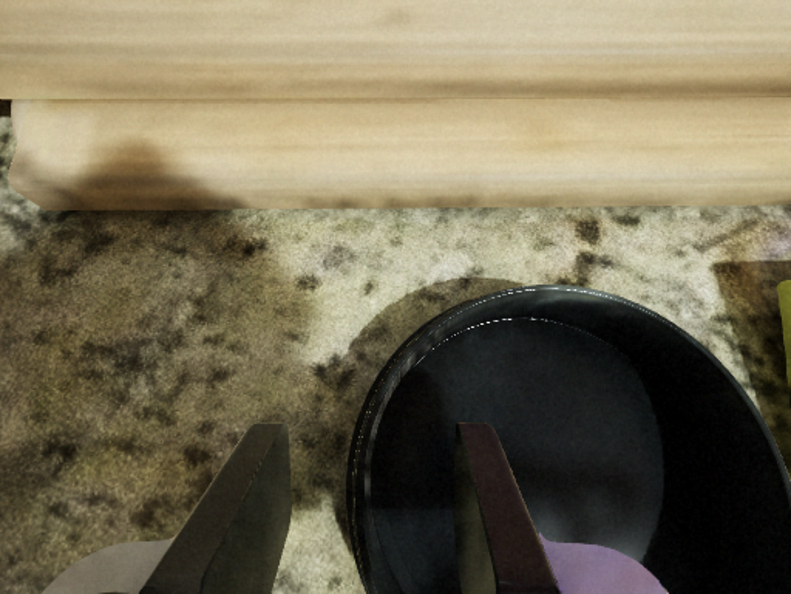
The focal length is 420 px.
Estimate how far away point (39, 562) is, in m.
0.11
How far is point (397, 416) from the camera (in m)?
0.11
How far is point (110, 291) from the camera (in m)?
0.13
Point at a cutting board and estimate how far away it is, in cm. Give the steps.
Pixel: (295, 175)
Edge pixels: (399, 99), (399, 208)
Apparent size = 208 − 99 = 109 px
Physical size ≈ 3.3 cm
Depth = focal length × physical size ÷ apparent size = 420 × 3.3 ÷ 109 = 12.7 cm
